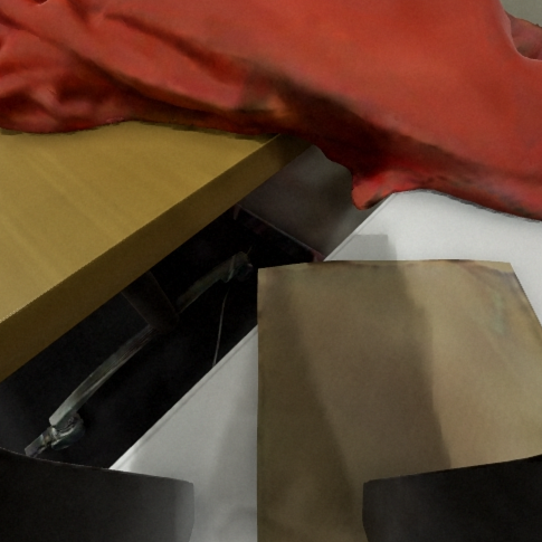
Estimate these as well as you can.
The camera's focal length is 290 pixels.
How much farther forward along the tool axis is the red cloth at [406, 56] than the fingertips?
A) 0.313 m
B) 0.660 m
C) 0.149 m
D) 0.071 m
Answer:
D
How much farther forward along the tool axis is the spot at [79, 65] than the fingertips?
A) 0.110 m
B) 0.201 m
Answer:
A
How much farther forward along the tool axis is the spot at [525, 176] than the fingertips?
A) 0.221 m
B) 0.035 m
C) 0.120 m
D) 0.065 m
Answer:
D
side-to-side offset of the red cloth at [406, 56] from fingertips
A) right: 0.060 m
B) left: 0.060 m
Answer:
A
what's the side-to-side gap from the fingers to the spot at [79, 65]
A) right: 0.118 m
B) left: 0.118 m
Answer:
B
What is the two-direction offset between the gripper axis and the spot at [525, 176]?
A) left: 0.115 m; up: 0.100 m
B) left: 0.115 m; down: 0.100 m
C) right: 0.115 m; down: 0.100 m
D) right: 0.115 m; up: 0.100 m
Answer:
D
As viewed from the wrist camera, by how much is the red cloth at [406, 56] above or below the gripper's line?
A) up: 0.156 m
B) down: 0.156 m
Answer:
A
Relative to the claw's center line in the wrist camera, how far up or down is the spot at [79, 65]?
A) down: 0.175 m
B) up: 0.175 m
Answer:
B
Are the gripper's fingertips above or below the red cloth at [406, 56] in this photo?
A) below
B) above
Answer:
A
